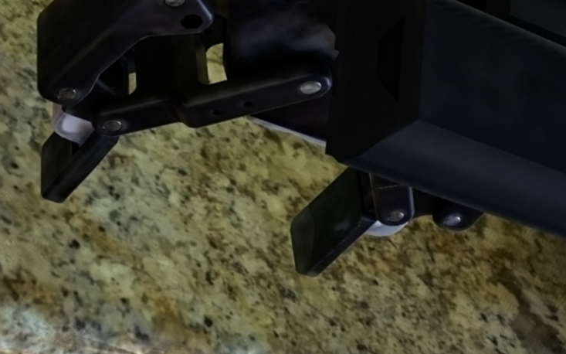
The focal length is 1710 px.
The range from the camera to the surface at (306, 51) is 466 mm.
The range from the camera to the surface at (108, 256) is 721 mm.
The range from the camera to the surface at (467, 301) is 846 mm.
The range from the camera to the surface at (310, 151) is 849 mm.
